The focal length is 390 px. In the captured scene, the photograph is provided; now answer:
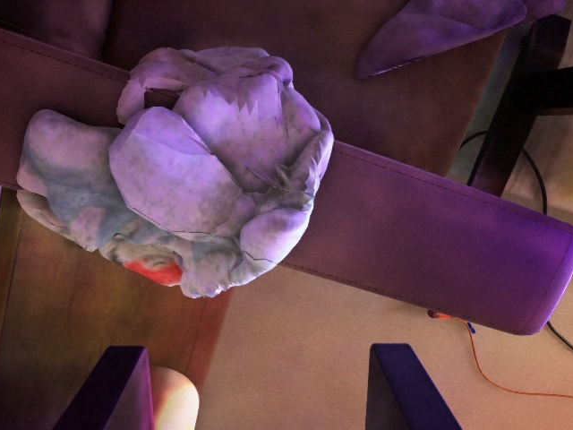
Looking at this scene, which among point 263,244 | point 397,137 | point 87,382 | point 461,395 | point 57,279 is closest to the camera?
point 87,382

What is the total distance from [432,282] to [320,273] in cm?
8.8

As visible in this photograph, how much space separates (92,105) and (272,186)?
129 mm

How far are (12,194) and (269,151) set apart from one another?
0.854 m

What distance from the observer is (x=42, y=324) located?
1.013 meters

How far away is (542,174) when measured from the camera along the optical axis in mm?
1054

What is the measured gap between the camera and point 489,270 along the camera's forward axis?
1.018 ft

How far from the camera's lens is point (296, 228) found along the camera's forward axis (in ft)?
0.773

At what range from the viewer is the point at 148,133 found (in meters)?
0.231

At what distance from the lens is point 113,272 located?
99.8 cm

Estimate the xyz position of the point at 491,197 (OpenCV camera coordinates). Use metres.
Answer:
(0.155, -0.013, 0.304)

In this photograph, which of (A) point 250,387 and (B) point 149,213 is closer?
(B) point 149,213

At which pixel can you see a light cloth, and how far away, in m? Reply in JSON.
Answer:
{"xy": [119, 191], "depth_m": 0.259}

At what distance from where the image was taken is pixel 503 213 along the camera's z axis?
0.301 meters

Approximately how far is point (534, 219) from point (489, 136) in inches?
27.68

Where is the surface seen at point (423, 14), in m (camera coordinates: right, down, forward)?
(0.149, -0.218, 0.434)

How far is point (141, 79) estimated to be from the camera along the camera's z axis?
0.253m

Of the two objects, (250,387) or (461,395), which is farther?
(461,395)
